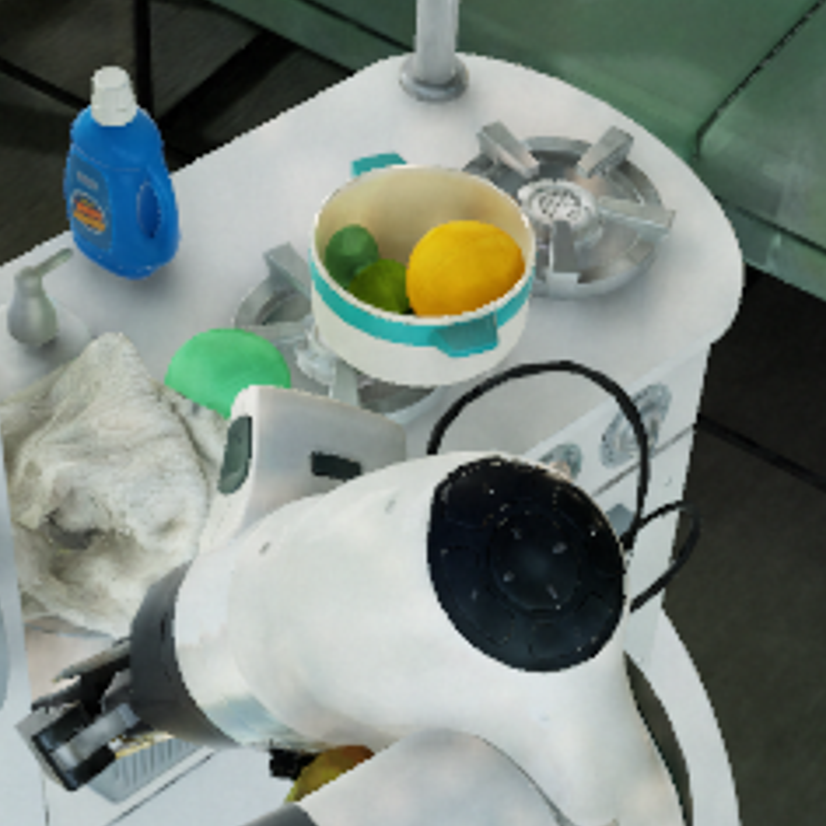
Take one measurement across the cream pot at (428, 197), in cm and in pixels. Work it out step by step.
Actual size ≈ 12.8 cm
Edge pixels: (308, 250), (528, 294)
Apparent size = √((528 − 308)² + (294 − 250)²) = 224 px
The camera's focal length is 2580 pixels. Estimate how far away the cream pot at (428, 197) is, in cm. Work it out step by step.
Depth = focal length × actual size ÷ apparent size = 2580 × 12.8 ÷ 224 = 147.4 cm
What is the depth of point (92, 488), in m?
1.353
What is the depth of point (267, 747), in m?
0.919
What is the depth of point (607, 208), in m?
1.533
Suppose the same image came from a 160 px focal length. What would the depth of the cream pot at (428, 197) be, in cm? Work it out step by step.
Depth = focal length × actual size ÷ apparent size = 160 × 12.8 ÷ 224 = 9.1 cm
